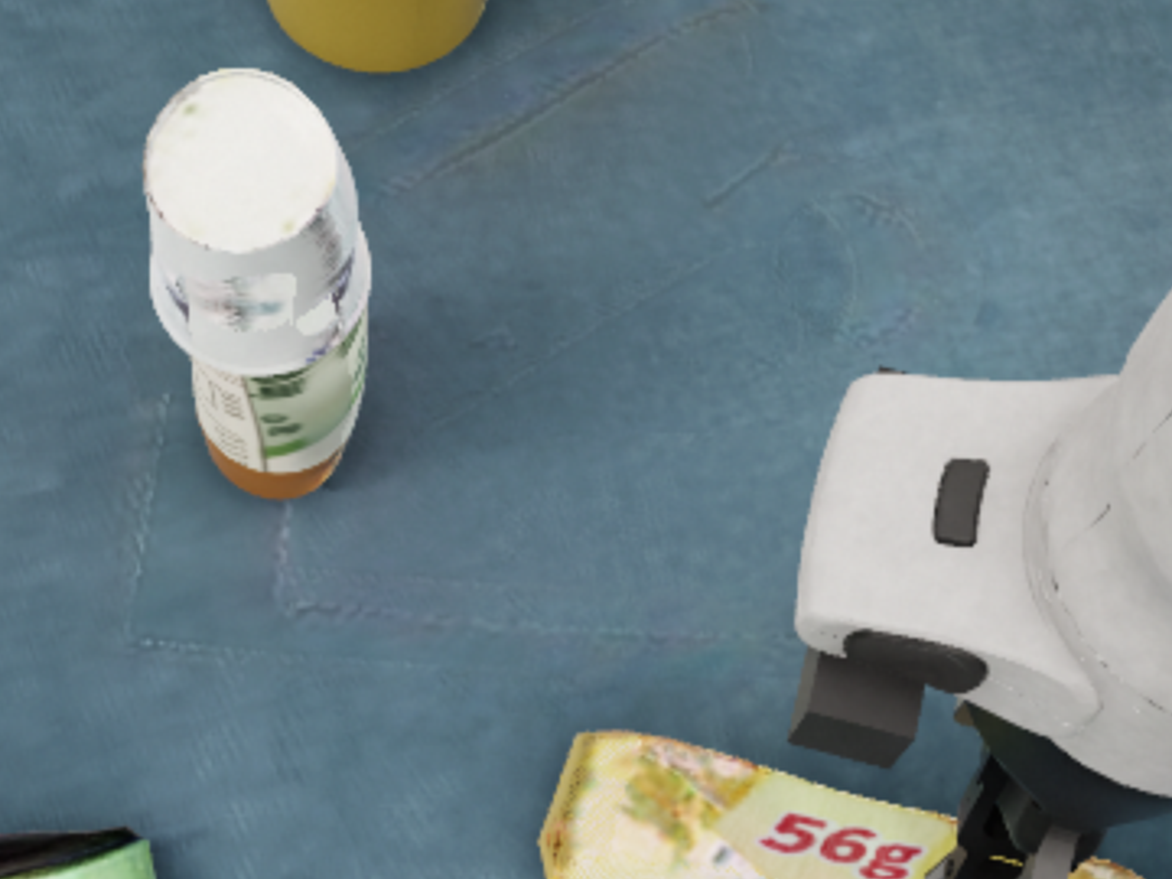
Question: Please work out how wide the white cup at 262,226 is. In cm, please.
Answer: 6.1

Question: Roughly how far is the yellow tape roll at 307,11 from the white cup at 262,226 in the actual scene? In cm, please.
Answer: 25.7

